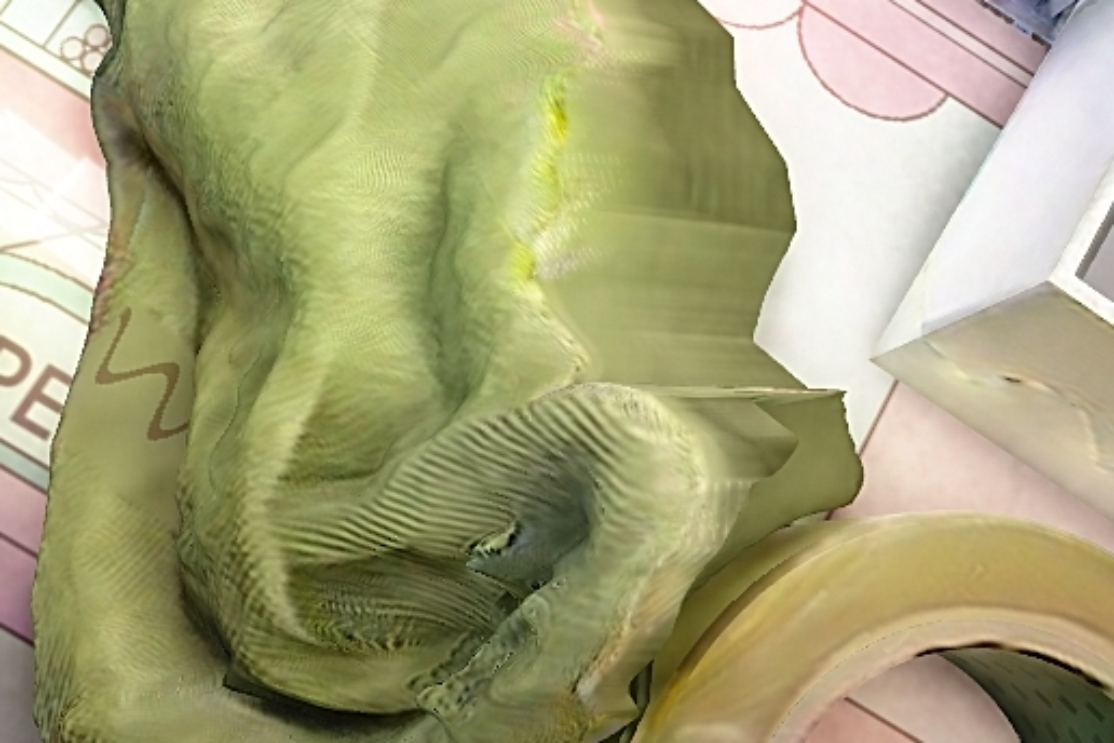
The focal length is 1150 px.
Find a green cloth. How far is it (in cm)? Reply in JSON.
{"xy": [294, 538], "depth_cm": 16.4}
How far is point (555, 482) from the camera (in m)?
0.157
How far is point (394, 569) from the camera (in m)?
0.171
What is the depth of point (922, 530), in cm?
18.0
